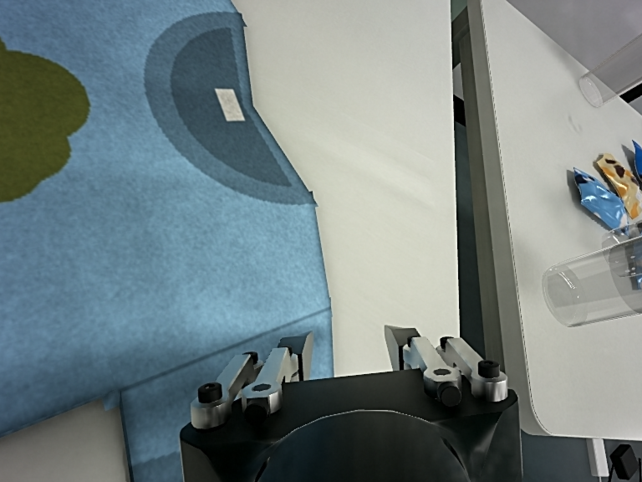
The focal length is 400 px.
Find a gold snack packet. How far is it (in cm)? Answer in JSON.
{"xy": [632, 197], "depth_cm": 58.1}
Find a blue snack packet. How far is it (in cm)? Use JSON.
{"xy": [615, 208], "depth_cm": 50.6}
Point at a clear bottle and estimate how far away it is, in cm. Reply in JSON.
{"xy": [623, 279], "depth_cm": 32.7}
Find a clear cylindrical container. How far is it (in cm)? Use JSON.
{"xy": [630, 63], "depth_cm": 57.8}
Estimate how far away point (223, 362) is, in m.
0.207
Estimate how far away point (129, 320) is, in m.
0.190
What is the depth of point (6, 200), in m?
0.180
